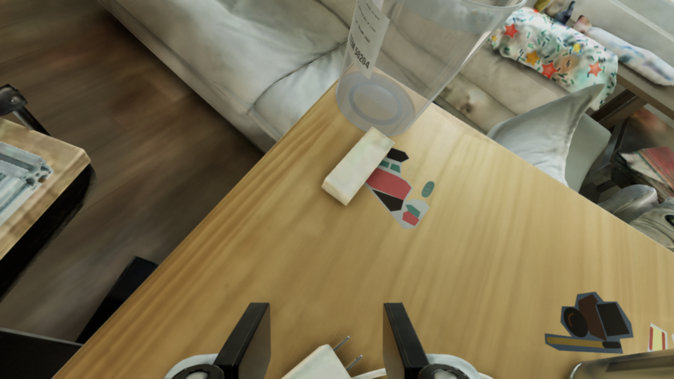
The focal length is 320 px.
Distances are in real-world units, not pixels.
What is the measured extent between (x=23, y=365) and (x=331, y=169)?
0.713m

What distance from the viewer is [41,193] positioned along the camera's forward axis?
0.440 meters

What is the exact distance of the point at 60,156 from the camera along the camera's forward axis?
47.0 centimetres

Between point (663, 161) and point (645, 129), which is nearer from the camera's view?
point (663, 161)

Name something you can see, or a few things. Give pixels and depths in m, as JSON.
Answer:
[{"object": "white power adapter", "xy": [320, 358], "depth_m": 0.175}, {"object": "wooden block", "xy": [375, 145], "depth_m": 0.278}]

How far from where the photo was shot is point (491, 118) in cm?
132.2

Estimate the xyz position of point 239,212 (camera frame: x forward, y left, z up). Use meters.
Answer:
(0.230, 0.070, -0.017)

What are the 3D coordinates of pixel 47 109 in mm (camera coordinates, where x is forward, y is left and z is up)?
(1211, 1095, 303)

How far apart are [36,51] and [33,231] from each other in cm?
130.7

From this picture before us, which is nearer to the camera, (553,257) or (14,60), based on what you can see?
(553,257)

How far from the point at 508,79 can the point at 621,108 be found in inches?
20.19

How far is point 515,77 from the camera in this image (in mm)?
1207

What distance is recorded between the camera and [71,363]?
0.545ft

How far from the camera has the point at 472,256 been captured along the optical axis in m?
0.266

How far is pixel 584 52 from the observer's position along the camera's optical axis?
1.096 m

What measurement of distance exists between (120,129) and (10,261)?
3.080 ft

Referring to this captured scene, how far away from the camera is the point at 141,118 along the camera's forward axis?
1301mm

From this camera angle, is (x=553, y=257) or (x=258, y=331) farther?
(x=553, y=257)
